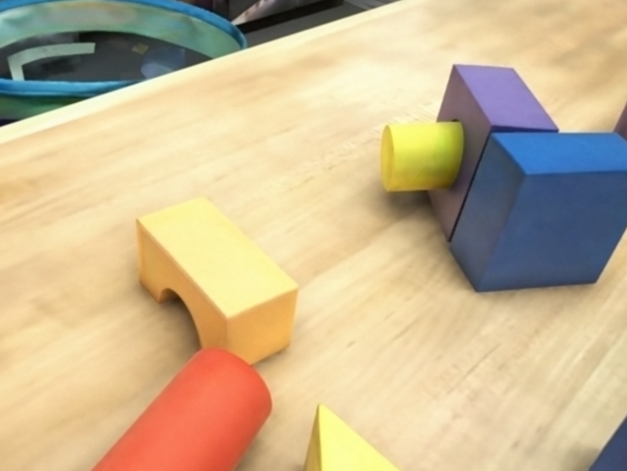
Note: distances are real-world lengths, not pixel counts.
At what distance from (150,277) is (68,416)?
0.077m

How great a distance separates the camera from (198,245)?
29.5cm

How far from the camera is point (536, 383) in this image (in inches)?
12.35

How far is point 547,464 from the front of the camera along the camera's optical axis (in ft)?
0.914

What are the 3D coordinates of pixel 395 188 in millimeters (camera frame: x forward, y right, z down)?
(390, 47, -27)

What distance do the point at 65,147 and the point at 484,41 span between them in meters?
0.419

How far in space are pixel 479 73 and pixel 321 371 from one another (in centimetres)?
20.3

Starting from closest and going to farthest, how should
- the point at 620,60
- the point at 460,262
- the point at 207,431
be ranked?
the point at 207,431 → the point at 460,262 → the point at 620,60

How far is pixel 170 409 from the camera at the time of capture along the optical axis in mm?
227

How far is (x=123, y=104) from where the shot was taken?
467 millimetres

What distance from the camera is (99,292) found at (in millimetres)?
320

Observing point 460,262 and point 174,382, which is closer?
point 174,382

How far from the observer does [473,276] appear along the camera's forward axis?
36.0 centimetres

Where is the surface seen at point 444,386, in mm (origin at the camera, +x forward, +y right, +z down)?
(304, 59, 69)

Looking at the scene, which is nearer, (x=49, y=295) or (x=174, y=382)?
(x=174, y=382)

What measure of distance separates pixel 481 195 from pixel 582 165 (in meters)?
0.050

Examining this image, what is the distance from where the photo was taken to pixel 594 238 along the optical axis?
35.5 centimetres
